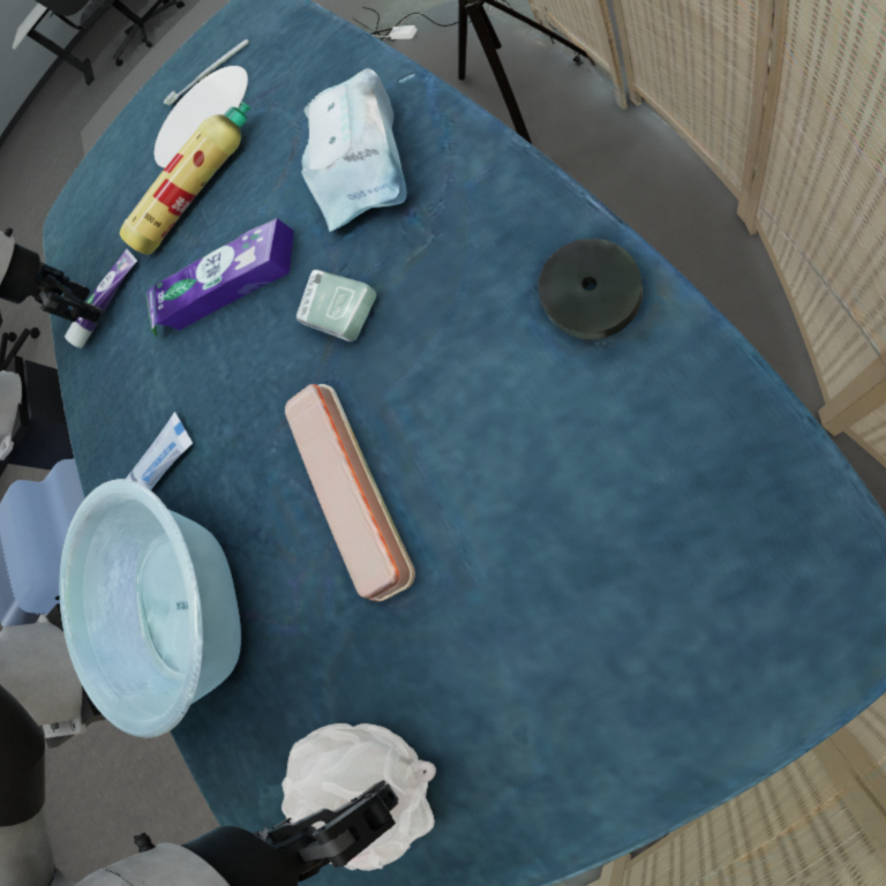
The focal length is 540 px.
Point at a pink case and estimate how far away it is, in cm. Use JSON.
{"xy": [358, 532], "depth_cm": 42.8}
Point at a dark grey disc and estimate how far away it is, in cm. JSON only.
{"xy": [558, 295], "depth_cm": 40.1}
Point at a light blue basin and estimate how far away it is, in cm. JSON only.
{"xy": [127, 565], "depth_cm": 55.8}
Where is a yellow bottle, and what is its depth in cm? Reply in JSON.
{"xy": [170, 185], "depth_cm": 59.1}
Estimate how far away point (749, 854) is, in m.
0.578
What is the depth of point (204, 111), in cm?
68.1
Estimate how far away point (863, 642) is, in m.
0.284
